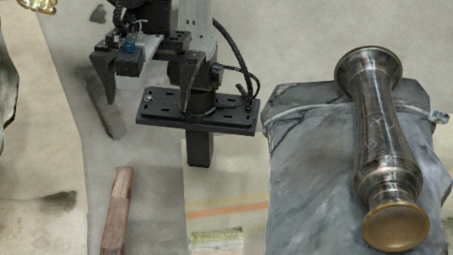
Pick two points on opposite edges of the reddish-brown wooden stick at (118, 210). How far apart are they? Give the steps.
Physical size ≈ 3.7 cm
Opposite edges: (108, 209), (128, 212)
Size in pixels = √((128 - 108)² + (212 - 209)²) = 20 px
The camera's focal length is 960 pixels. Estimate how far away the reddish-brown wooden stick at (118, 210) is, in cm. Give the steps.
Depth = focal length · physical size / size in pixels = 960 · 3.7 / 20 = 177.6 cm
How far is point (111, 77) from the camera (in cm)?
128.3
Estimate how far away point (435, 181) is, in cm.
140.4
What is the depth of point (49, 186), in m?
1.74
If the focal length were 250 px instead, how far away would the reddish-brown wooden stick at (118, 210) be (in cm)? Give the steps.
Depth = focal length · physical size / size in pixels = 250 · 3.7 / 20 = 46.2 cm
